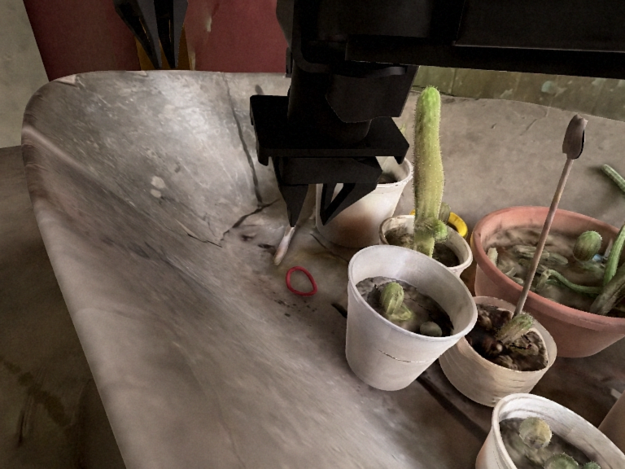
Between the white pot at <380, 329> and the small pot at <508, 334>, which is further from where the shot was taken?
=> The small pot.
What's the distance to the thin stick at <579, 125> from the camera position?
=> ~0.237 m.
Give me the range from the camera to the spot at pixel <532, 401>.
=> ~0.262 m.
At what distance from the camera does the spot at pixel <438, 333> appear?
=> ~0.281 m.
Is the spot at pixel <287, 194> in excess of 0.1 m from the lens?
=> Yep.
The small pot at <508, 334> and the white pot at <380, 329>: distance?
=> ~0.133 m.
